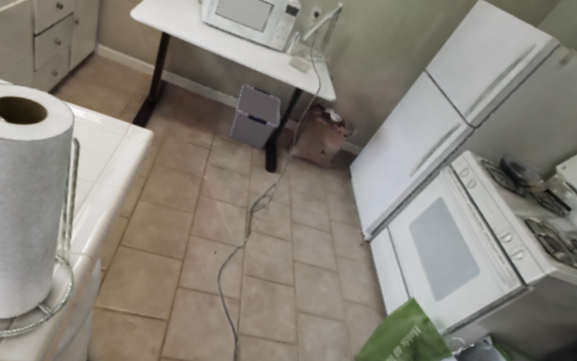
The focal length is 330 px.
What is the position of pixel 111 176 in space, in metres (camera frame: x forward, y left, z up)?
(0.637, 0.342, 0.009)

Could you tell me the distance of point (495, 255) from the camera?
146.2cm

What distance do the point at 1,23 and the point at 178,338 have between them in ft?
4.853

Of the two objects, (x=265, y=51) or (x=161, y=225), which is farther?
(x=265, y=51)

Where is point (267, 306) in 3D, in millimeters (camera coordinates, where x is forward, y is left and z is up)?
(1653, 107, -623)

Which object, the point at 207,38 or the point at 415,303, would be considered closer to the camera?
the point at 415,303

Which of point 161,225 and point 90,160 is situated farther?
point 161,225

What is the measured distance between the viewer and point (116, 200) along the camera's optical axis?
598 millimetres

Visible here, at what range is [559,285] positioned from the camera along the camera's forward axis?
132.5cm

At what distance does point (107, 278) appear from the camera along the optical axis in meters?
1.413

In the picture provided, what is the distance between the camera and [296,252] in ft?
6.539

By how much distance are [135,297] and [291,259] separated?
0.854 metres

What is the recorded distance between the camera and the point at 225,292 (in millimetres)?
1610

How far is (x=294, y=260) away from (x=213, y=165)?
2.709 feet

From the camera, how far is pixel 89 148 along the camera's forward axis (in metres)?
0.662

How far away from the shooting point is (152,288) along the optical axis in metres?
1.468

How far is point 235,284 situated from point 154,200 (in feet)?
2.077

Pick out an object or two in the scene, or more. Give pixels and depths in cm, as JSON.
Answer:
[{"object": "white microwave", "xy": [265, 8], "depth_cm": 193.2}, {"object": "metal paper towel holder", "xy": [71, 205], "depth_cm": 41.2}, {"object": "white paper towel roll", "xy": [11, 243], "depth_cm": 33.0}]
